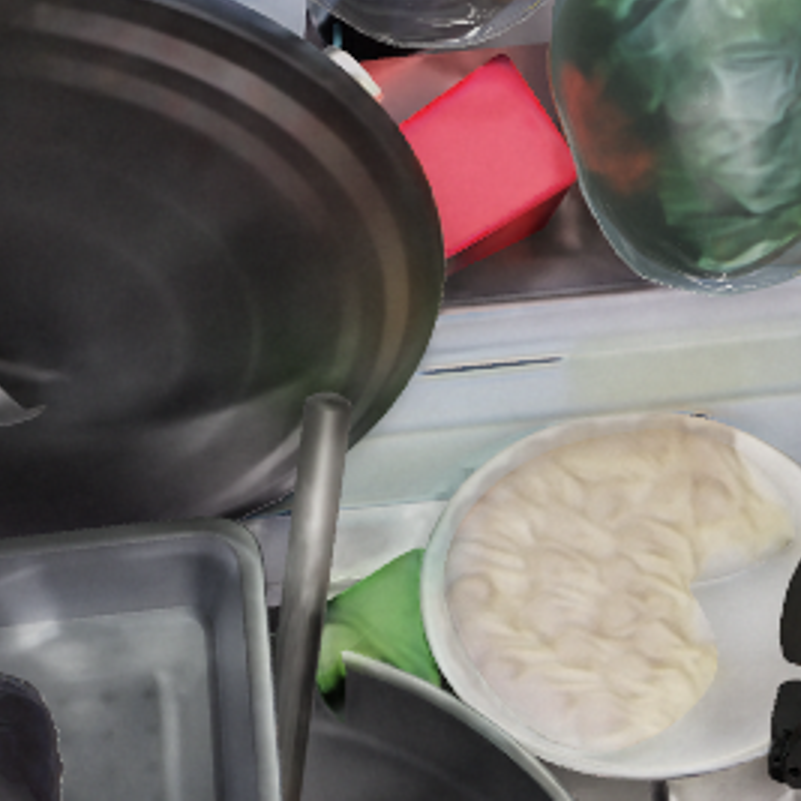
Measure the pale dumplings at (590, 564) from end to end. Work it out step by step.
Real size ≈ 16.1 cm
Edges: (477, 500), (713, 634)
Apparent size = √((713 - 477)² + (634 - 500)²) = 271 px
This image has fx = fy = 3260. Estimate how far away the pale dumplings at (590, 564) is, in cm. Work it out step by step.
Depth = focal length · real size / apparent size = 3260 · 16.1 / 271 = 193.7 cm
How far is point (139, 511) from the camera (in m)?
1.88
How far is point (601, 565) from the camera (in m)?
1.84
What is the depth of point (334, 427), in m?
1.73
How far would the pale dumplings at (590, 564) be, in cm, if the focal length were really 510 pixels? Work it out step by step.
Depth = focal length · real size / apparent size = 510 · 16.1 / 271 = 30.3 cm
